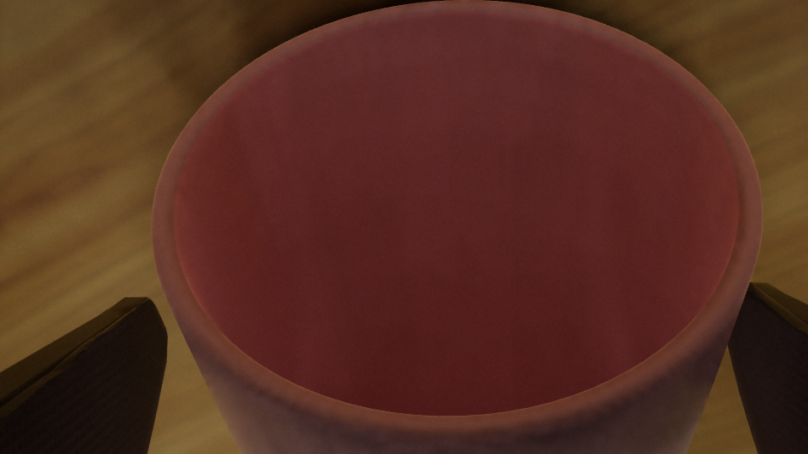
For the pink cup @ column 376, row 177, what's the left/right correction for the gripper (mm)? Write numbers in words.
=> left by eleven millimetres
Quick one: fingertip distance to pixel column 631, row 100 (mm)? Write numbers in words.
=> forty millimetres
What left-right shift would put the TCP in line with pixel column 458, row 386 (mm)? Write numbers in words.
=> right by four millimetres
